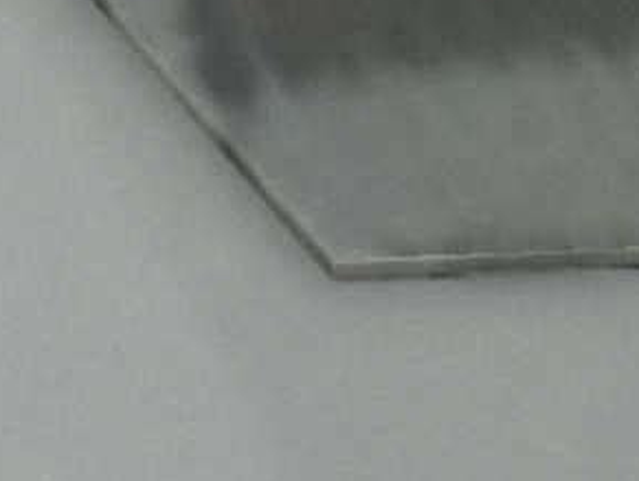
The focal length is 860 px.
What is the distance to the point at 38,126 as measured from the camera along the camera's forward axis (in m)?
0.102

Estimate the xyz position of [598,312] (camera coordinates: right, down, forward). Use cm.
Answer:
(3.1, 0.8, 9.3)

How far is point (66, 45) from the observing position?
10.7cm

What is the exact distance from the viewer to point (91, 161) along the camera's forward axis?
10.0 cm

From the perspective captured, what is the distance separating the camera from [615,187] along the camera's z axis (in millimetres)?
93

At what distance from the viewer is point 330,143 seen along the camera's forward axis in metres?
0.095

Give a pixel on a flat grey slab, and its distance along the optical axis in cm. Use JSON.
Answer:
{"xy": [391, 56], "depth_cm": 10.1}

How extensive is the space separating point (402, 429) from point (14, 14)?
70 mm

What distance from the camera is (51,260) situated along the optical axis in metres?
0.094

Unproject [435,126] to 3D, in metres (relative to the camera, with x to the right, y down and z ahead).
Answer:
(0.013, -0.013, 0.097)

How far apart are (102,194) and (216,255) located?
0.015 metres

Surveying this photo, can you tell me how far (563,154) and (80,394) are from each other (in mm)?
57

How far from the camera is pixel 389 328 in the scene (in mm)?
91

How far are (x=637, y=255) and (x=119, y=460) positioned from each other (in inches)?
2.28

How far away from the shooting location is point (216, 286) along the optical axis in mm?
93
